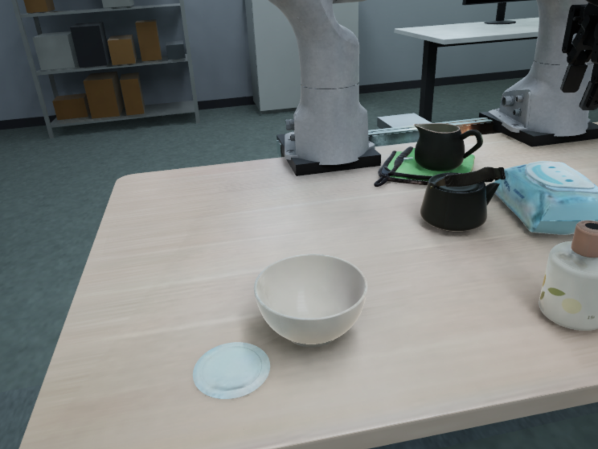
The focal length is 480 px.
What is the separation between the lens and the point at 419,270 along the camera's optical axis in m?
0.622

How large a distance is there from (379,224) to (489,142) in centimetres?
46.0

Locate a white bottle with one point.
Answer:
(575, 287)

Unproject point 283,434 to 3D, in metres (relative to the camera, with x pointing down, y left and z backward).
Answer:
(0.177, 0.013, -0.411)

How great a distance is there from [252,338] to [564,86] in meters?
0.528

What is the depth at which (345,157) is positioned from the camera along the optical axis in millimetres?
917

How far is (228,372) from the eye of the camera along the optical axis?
474 millimetres

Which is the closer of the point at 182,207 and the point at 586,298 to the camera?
the point at 586,298

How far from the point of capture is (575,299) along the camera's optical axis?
49.5 cm

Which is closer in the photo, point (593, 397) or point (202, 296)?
point (593, 397)

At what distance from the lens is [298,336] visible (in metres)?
0.468

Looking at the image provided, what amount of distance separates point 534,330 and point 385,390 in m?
0.184

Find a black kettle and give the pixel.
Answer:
(442, 210)

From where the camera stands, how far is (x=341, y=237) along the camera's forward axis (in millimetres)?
706

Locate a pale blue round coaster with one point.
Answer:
[226, 381]

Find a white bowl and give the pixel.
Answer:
(325,283)

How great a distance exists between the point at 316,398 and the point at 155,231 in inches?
16.29

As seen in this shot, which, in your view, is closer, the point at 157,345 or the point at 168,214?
the point at 157,345

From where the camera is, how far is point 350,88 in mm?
877

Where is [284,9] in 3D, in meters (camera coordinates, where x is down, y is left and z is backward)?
(-0.364, 0.025, -0.808)

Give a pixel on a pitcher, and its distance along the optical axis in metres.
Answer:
(434,154), 0.868 metres

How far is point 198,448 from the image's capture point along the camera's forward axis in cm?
40.2
